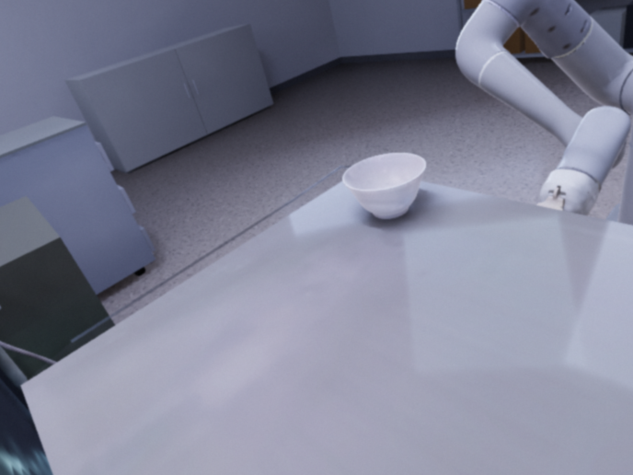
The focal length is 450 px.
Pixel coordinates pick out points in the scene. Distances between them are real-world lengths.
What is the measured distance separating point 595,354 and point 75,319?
48.84 inches

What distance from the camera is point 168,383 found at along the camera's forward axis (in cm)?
49.4

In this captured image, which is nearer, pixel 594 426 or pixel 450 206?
pixel 594 426

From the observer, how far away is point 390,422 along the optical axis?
38.6 centimetres

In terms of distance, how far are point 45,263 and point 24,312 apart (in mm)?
133

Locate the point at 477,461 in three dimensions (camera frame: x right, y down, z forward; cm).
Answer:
(12.3, 17.0, 34.0)

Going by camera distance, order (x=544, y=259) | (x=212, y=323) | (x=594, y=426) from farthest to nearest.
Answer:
(x=212, y=323)
(x=544, y=259)
(x=594, y=426)

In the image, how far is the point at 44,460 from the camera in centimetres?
90.8

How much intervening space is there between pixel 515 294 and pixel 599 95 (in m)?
0.90

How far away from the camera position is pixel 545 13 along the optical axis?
3.098ft

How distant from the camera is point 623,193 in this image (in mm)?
1148

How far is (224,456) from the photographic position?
1.313 ft

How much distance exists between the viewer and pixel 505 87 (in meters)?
0.92

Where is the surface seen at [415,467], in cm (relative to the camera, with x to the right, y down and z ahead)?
(7.7, 17.8, 34.8)

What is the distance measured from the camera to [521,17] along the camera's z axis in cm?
94.2

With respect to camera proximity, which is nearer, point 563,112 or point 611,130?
point 611,130

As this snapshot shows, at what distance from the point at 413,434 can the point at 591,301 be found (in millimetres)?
229
